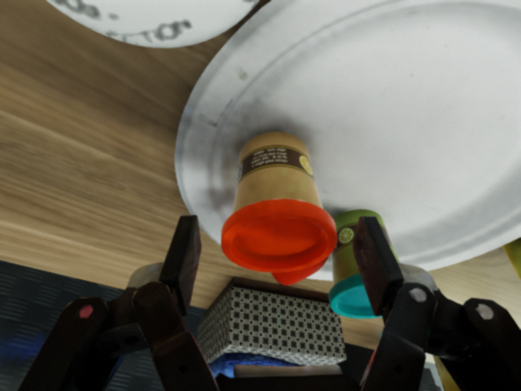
Question: What's the straight-line gap from fingertip to pixel (347, 193)?
A) 16.0cm
B) 24.8cm
C) 10.3cm
D) 6.6cm
Answer: D

Question: Which one are the fingertips closer to: pixel (488, 12) or the patterned box at (293, 332)?
A) pixel (488, 12)
B) the patterned box at (293, 332)
Answer: A

Question: What is the depth gap between the gripper fingertips and the black patterned box at (311, 294), along the approach direction only?
A) 7.3cm
B) 3.4cm
Answer: A

Question: lateral delta fingertips to the black patterned box at (311, 294)
A) right 4.1cm
B) left 4.1cm
Answer: A

Question: What's the distance from my viewpoint to pixel (392, 230)?
A) 11.5cm
B) 23.4cm
Answer: B

Question: Can you see if pixel (392, 230) is left of the fingertips?
A) Yes
B) No
Answer: B

